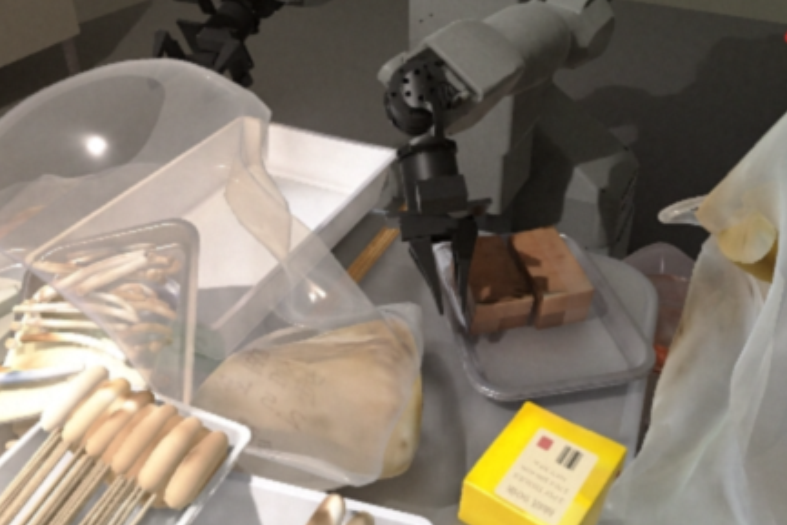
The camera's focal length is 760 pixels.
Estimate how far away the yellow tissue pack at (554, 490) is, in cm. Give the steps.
True size ≈ 9.7 cm
Edges: (482, 456), (599, 512)
Apparent size = √((599 − 482)² + (512 − 456)²) = 130 px
Depth = focal length × true size ÷ apparent size = 760 × 9.7 ÷ 130 = 56.7 cm
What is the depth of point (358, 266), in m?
0.896
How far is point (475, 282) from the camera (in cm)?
79.1
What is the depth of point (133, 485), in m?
0.524
